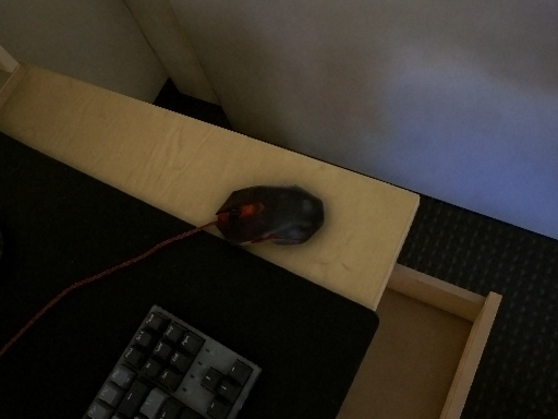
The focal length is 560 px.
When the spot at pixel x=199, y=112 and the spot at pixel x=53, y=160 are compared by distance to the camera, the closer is the spot at pixel x=53, y=160.
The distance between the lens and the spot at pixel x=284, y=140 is 149 cm.
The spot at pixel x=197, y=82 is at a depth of 155 cm.
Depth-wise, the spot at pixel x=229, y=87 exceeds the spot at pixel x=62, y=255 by 70 cm.
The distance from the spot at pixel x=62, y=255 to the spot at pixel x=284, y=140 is 90 cm.
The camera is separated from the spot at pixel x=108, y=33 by 133 cm.
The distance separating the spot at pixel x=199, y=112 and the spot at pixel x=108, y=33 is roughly 38 cm.
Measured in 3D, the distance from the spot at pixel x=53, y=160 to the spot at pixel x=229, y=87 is 70 cm.
